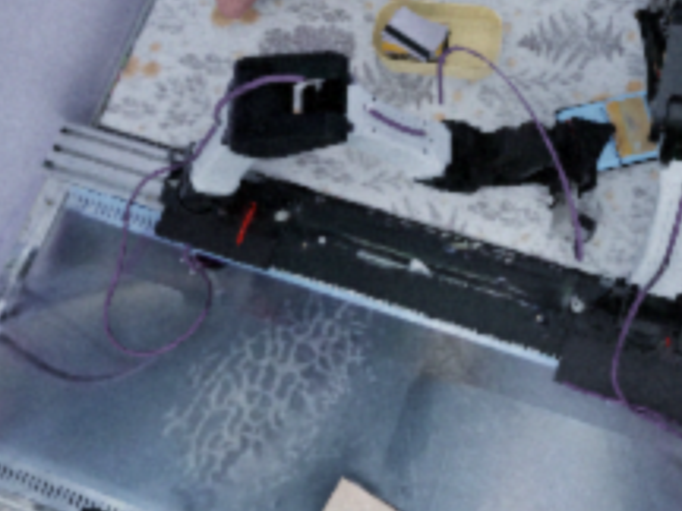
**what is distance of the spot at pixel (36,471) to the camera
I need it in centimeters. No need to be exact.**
About 120 centimeters

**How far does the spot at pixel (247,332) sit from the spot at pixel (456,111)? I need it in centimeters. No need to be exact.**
About 43 centimeters

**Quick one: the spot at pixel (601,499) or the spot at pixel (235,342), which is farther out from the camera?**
The spot at pixel (235,342)

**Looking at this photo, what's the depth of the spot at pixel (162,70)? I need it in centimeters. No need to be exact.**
About 128 centimeters

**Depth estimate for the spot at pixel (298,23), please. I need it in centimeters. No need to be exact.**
About 123 centimeters

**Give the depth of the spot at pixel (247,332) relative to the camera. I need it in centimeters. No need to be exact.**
About 114 centimeters

